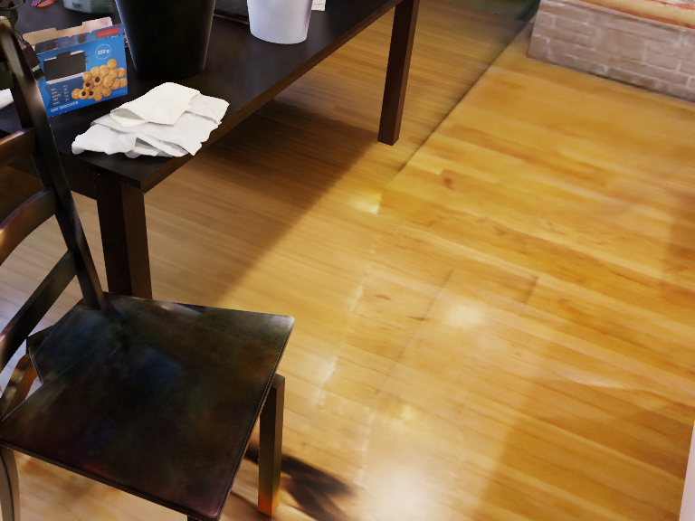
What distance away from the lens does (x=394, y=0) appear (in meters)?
2.461

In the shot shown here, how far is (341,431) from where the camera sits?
79.59 inches

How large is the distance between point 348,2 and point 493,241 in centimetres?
97.3

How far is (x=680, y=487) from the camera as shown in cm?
198.0

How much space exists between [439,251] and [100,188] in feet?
4.507

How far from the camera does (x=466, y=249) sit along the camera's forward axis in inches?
106.30

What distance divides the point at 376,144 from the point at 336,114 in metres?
0.289

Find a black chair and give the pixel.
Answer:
[109, 421]

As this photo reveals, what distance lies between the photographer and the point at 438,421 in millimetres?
2079

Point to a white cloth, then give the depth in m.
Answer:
[99,131], 1.588 m

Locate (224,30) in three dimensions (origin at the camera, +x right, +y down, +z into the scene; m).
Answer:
(-0.338, -0.635, 2.117)

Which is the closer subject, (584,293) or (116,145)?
(116,145)

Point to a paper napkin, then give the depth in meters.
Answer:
(178, 98), 1.697 meters

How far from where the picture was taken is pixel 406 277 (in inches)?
100.29

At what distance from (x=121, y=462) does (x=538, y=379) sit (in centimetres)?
130.3

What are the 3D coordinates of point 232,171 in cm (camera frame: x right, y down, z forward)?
(-44.3, -34.3, 295.1)

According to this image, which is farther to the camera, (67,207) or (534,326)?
(534,326)

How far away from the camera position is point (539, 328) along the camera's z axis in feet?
7.903

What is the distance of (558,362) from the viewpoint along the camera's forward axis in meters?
2.300

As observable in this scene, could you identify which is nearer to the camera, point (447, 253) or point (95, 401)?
point (95, 401)
